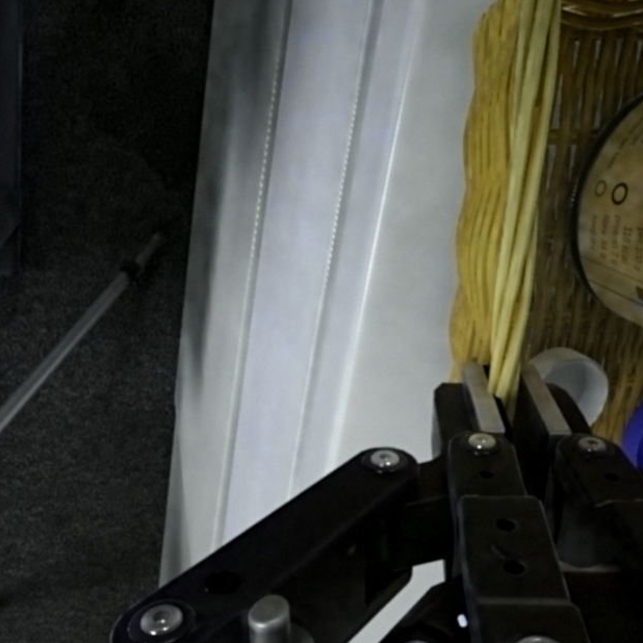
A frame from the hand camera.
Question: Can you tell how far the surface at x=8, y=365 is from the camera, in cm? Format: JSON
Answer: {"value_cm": 111.7}

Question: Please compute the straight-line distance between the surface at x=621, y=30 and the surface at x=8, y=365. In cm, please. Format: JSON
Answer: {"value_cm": 109.4}

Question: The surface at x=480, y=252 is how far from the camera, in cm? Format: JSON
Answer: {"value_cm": 15.4}

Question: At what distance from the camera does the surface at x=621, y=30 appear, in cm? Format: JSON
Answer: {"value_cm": 19.1}

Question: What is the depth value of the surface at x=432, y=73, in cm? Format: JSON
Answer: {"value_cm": 21.9}

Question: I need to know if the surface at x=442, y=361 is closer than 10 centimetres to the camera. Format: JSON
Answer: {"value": false}

